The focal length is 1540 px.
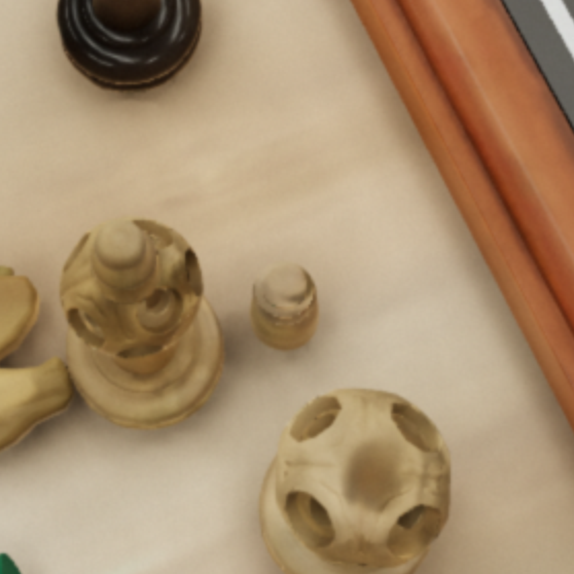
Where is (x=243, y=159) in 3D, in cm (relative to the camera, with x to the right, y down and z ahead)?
(-0.8, -2.4, 28.6)

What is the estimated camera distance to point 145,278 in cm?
21.7

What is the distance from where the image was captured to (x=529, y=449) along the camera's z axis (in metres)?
0.27

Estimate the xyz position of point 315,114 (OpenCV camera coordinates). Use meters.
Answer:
(0.005, -0.032, 0.289)

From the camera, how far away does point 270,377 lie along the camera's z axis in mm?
276

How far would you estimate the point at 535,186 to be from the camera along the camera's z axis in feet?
0.88

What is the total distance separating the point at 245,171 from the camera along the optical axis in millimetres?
286

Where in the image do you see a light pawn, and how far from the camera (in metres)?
(163, 313), 0.228 metres

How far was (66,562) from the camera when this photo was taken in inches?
10.48

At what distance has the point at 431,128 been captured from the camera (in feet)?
0.91

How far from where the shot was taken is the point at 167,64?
282mm
